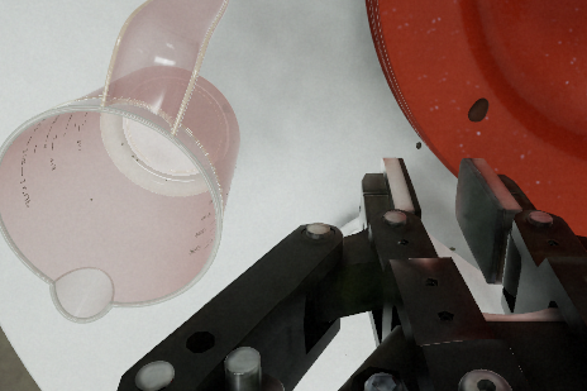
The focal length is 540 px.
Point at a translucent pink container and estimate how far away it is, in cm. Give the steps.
Location: (146, 108)
Edge pixels: (88, 93), (222, 228)
Apparent span = sqrt((222 - 88)**2 + (228 - 93)**2) = 190 px
True span ~ 6.6 cm
Distance = focal length * true span / apparent span = 540 * 6.6 / 190 = 18.8 cm
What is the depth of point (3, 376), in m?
1.355
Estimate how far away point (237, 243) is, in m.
0.298
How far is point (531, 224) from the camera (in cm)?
12.4
